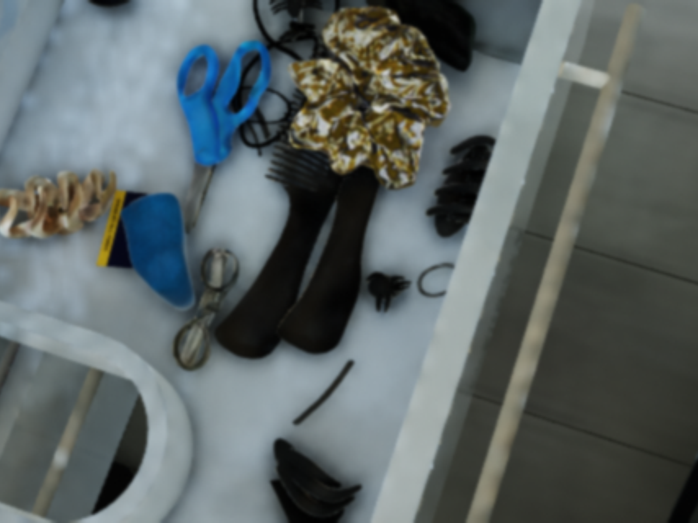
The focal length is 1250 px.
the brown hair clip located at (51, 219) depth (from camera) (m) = 0.790
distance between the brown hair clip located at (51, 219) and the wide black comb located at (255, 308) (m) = 0.144
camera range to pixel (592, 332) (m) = 1.376
